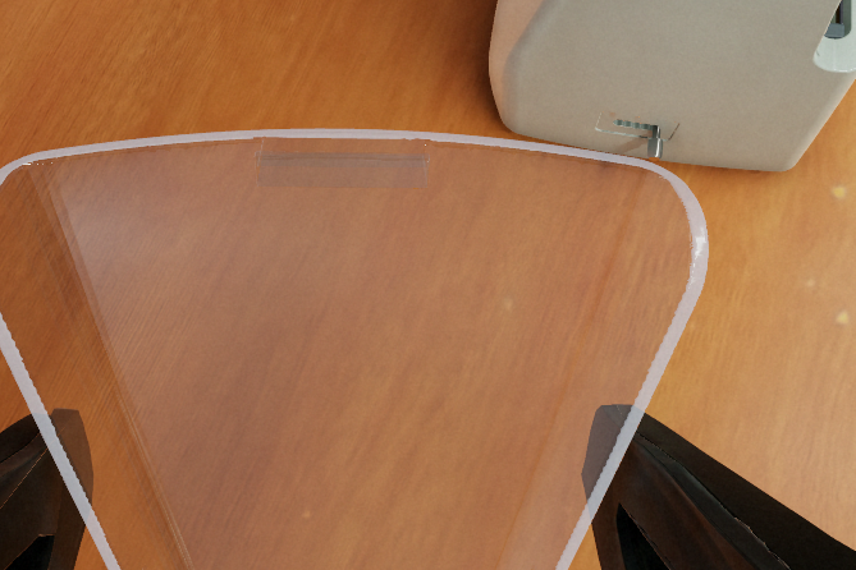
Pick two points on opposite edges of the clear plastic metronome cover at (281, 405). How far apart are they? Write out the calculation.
Physical size ≈ 7.0 cm
Opposite edges: (28, 405), (647, 405)
Size in the image = 647 − 28 = 619 px
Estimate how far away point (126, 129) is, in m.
0.28
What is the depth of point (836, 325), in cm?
21.8
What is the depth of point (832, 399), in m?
0.21
